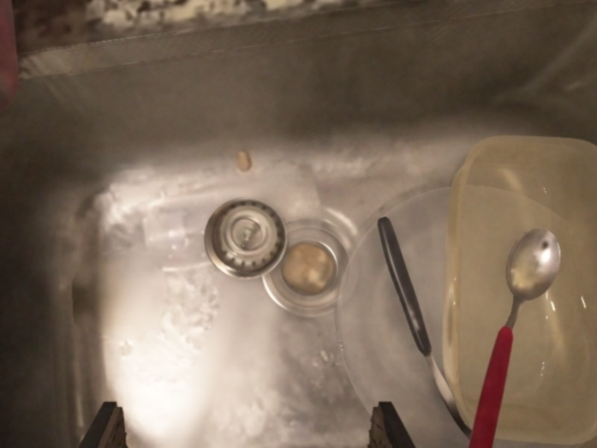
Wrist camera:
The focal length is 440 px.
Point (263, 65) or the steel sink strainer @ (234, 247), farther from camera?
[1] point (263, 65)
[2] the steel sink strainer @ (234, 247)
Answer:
2
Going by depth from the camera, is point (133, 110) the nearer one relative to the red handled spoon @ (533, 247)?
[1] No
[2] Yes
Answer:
2
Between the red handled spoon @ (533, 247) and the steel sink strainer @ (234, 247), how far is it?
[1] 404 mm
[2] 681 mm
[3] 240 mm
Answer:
3
